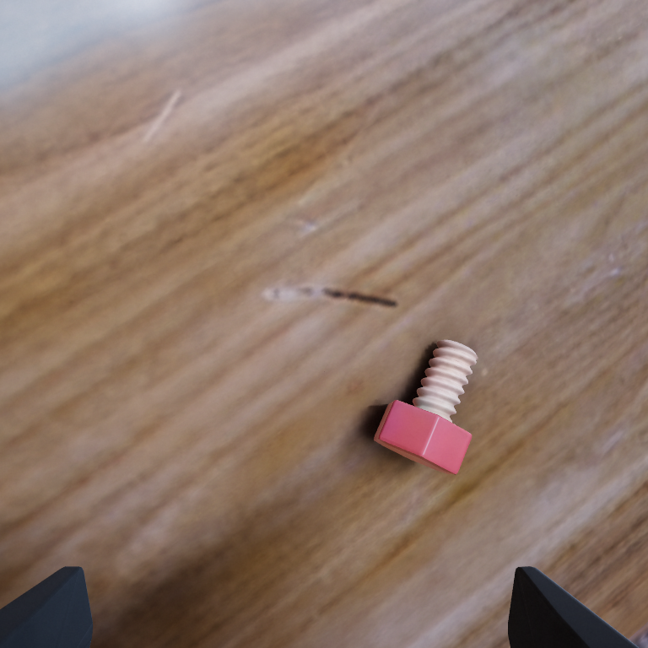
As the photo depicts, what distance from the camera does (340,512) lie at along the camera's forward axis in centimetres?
18.5

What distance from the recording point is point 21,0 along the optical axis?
0.127 meters

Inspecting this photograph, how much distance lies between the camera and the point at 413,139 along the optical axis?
0.166 meters

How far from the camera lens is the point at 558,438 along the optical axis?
21.0 centimetres

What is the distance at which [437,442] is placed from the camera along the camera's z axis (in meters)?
0.162

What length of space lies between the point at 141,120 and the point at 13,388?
0.219 ft

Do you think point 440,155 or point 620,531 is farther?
point 620,531

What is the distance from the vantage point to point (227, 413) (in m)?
0.165

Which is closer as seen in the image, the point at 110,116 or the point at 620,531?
the point at 110,116

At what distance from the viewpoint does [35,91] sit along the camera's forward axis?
0.132 metres

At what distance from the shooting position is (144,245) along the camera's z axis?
14.7cm

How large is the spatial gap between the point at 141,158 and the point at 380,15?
0.222ft

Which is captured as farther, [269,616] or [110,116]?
[269,616]

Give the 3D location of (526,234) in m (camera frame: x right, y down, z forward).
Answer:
(0.059, -0.026, 0.186)

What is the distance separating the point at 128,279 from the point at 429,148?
0.277ft

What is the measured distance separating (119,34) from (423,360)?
0.113 meters

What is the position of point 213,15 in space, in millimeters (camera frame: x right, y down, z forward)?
(-25, -68, 141)

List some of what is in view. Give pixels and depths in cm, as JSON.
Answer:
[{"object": "red screw", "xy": [432, 444], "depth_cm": 16.1}]
